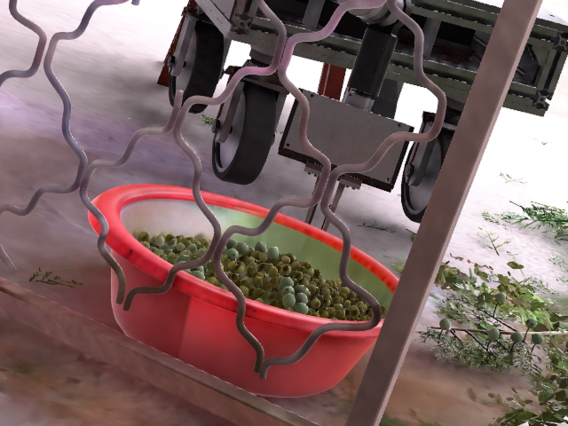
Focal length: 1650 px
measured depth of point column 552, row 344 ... 2.1 m
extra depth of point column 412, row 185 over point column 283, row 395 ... 0.8 m
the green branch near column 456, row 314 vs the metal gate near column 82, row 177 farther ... the green branch
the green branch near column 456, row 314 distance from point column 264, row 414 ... 0.6 m
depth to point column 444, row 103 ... 1.5 m
